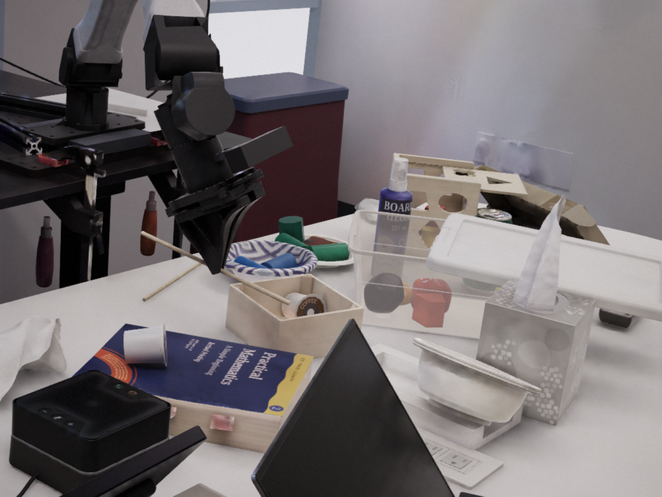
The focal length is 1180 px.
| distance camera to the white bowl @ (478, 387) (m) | 1.30 |
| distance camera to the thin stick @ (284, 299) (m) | 1.37 |
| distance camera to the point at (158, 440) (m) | 1.20 |
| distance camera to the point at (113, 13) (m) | 1.61 |
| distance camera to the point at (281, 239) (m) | 1.87 |
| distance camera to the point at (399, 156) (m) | 2.03 |
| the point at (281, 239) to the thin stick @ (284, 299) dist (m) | 0.50 |
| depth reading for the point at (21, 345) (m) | 1.34 |
